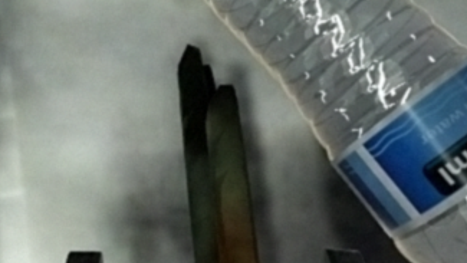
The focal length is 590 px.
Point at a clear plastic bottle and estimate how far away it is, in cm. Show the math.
Location: (365, 66)
Edge pixels: (336, 170), (466, 46)
Size in pixels = √((466 - 336)² + (170 - 46)²) = 180 px
Real size ≈ 6.1 cm
Distance from the camera = focal length · real size / size in pixels = 590 · 6.1 / 180 = 20.0 cm
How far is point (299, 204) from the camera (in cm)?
23.8
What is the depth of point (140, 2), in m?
0.269
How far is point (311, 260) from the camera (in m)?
0.231
